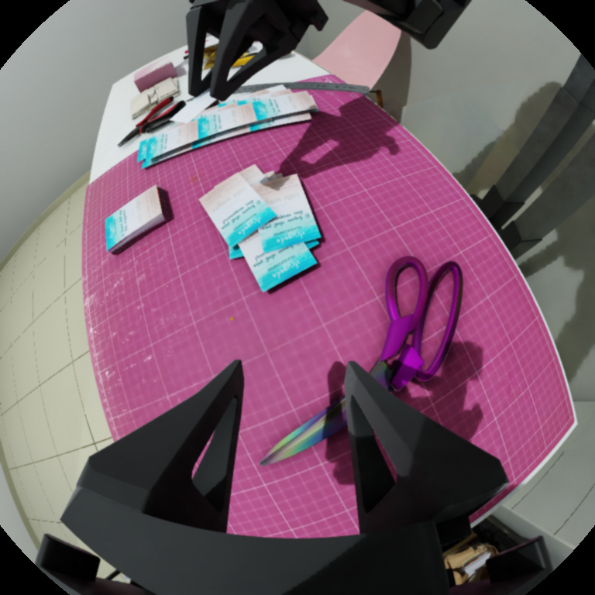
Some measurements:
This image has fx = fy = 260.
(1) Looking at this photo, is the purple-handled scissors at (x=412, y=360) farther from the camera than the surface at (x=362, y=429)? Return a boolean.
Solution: True
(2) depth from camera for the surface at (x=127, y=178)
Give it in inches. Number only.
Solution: 11.2
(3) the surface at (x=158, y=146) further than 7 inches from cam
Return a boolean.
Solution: True
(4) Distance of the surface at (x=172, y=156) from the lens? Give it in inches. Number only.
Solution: 10.9
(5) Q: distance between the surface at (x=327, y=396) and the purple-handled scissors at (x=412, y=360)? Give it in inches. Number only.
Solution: 2.8
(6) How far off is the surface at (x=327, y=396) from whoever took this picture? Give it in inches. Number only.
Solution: 7.4
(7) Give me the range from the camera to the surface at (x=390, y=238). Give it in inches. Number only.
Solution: 8.6
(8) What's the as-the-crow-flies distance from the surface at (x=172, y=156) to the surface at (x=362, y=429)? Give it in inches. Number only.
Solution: 14.1
